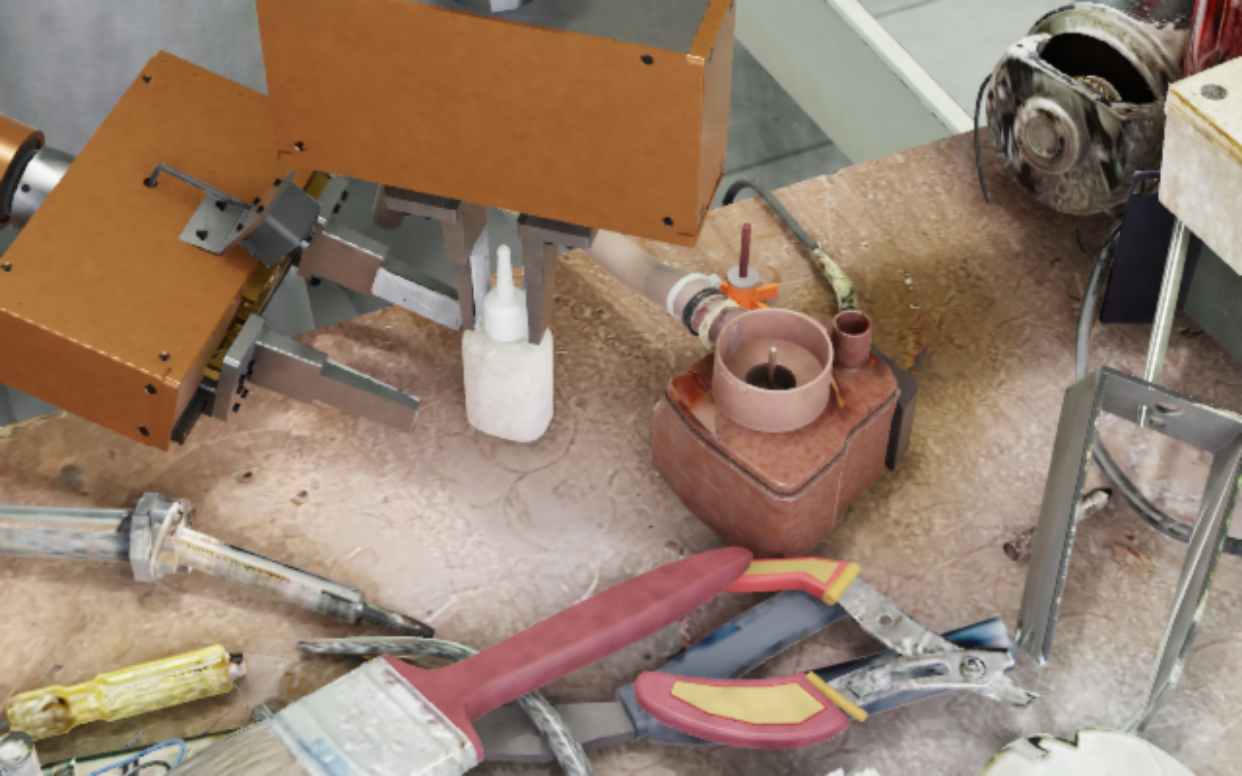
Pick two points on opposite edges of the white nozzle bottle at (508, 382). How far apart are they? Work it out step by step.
Actual span ~ 3.5 cm
Opposite edges: (464, 382), (553, 382)
Span in the image = 553 - 464 = 89 px
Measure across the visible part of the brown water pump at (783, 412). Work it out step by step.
Actual span ~ 10.2 cm
Opposite edges: (687, 509), (871, 326)
Span in the image = sqrt((871 - 687)**2 + (509 - 326)**2) = 260 px
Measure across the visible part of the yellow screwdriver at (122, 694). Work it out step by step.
Actual span ~ 1.7 cm
Opposite edges: (116, 670), (128, 716)
Span in the image = sqrt((128 - 116)**2 + (716 - 670)**2) = 48 px
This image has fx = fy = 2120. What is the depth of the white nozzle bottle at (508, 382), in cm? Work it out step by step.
Distance = focal length * actual span / span in the image = 2120 * 3.5 / 89 = 83.4 cm
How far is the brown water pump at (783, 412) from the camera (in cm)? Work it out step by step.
Distance = focal length * actual span / span in the image = 2120 * 10.2 / 260 = 83.2 cm
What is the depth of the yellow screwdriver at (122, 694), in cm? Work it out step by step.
Distance = focal length * actual span / span in the image = 2120 * 1.7 / 48 = 75.1 cm
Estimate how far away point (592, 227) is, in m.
0.753
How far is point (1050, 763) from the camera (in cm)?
73.8
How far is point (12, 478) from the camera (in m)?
0.839
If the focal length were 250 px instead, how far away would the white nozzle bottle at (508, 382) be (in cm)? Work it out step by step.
Distance = focal length * actual span / span in the image = 250 * 3.5 / 89 = 9.8 cm
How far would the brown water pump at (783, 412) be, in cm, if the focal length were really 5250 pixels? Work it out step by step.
Distance = focal length * actual span / span in the image = 5250 * 10.2 / 260 = 206.0 cm
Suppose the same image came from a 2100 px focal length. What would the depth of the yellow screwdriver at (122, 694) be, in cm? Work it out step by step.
Distance = focal length * actual span / span in the image = 2100 * 1.7 / 48 = 74.4 cm
